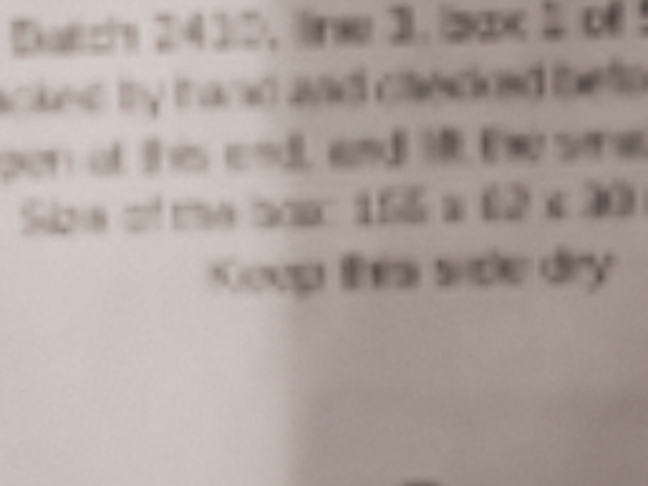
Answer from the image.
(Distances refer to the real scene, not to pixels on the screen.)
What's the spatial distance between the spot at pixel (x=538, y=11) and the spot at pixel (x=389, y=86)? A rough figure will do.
1 centimetre
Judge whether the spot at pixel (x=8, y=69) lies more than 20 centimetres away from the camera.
no
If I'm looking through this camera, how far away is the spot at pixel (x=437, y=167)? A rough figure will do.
10 centimetres
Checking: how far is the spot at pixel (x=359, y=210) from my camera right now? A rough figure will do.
10 centimetres
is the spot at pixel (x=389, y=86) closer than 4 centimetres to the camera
no
